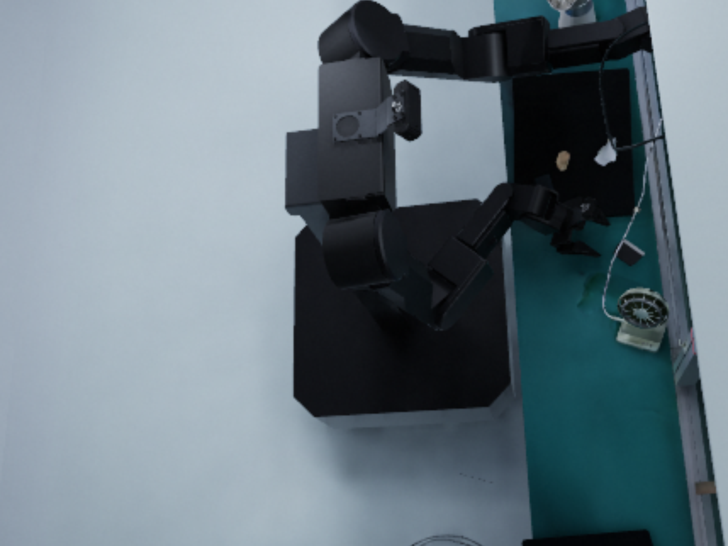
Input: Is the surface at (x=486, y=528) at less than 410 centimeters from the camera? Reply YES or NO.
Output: YES
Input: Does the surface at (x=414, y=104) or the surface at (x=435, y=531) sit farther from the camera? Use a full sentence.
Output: Between the surface at (x=435, y=531) and the surface at (x=414, y=104), the one that lies farther from the camera is the surface at (x=435, y=531).
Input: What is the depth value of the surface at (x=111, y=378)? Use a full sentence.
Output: Measured from the camera, the surface at (x=111, y=378) is 273 centimeters away.
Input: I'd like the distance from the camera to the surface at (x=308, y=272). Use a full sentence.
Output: Measured from the camera, the surface at (x=308, y=272) is 242 centimeters away.
